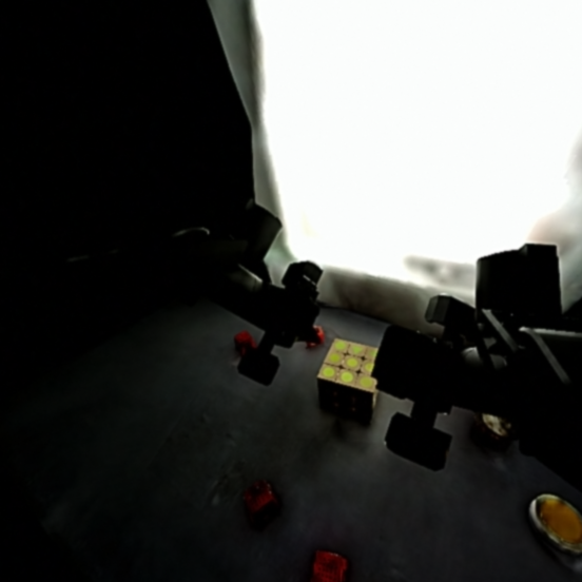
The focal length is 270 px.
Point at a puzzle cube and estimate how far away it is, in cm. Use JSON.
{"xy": [353, 387], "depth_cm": 39.7}
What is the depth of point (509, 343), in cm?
15.2
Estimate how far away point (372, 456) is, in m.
0.403
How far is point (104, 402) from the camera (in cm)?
50.1
